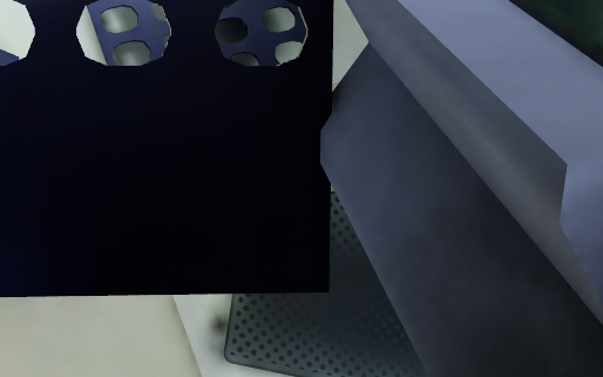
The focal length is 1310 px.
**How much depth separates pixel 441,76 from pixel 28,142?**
3.5cm

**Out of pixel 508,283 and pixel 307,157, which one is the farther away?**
pixel 307,157

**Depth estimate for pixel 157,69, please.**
11.2cm

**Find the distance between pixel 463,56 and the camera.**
7.3cm

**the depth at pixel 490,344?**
7.2cm

